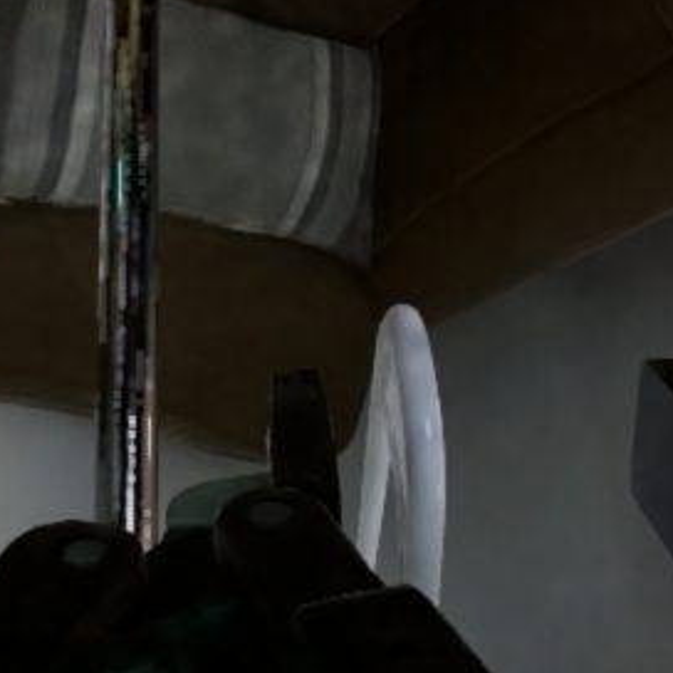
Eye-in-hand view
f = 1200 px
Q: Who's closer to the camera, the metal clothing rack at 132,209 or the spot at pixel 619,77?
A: The metal clothing rack at 132,209
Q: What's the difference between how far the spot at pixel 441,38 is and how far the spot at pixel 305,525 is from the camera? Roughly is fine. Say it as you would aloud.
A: One hundred fifty-four centimetres
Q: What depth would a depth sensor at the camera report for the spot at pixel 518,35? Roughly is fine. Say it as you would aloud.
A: One hundred fifty-four centimetres
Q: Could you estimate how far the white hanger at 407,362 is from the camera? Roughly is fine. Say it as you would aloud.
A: Nineteen centimetres
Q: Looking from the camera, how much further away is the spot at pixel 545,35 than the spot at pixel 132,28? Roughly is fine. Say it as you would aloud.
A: Ninety-seven centimetres
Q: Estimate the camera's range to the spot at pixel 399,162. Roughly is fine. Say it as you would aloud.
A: One hundred seventy-one centimetres
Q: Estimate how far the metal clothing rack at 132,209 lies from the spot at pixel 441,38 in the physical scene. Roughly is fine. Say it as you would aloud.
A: One hundred twenty-four centimetres
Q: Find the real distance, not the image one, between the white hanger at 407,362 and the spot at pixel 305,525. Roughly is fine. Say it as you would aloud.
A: Seven centimetres
